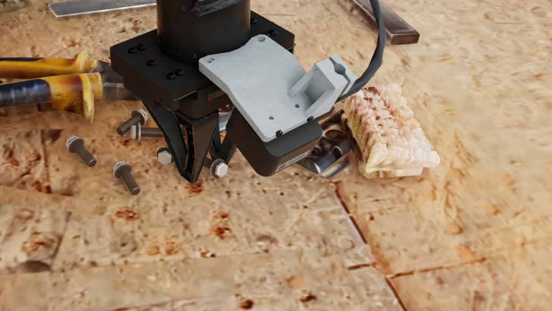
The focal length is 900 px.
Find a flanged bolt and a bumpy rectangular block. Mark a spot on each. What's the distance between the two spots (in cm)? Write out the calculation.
Flanged bolt: at (133, 121), depth ≈ 65.4 cm
Bumpy rectangular block: at (381, 137), depth ≈ 63.2 cm
Gap in the image plane ≈ 17.7 cm
Depth gap = 65.4 − 63.2 = 2.2 cm
Straight-line distance = √(gap in the image plane² + depth gap²) = √(17.7² + 2.2²) = 17.8 cm
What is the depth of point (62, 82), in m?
0.654
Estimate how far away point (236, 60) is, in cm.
53.2
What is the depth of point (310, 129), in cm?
52.3
